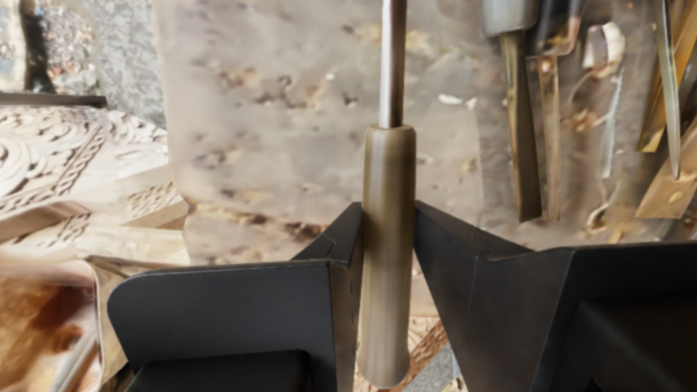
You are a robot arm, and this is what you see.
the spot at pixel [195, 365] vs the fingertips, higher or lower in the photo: lower
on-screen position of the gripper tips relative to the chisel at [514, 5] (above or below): below
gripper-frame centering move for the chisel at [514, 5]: 5.4cm right; 8.2cm up
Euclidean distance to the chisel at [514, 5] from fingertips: 9.9cm
